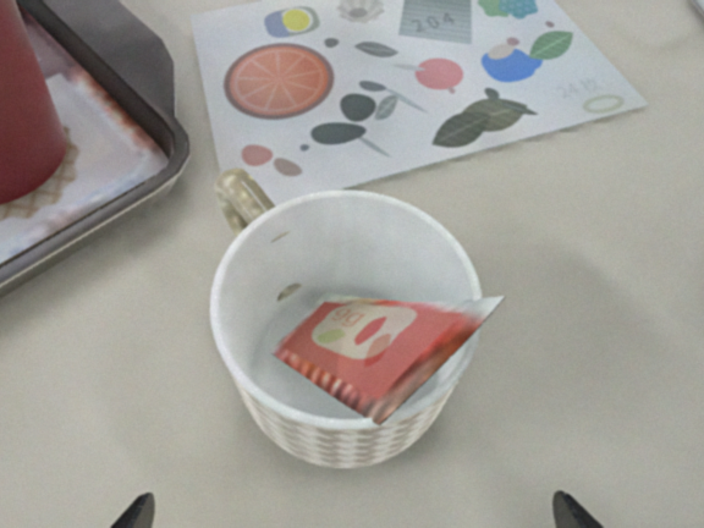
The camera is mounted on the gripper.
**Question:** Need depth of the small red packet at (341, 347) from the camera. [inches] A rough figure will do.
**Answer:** 8in

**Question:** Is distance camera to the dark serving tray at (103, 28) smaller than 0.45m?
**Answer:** yes

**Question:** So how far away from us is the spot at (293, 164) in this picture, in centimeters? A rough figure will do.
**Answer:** 28cm

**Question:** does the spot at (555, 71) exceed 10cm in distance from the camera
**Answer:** yes

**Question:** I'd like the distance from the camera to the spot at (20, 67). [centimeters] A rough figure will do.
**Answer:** 23cm

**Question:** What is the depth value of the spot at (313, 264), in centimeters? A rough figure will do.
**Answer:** 23cm

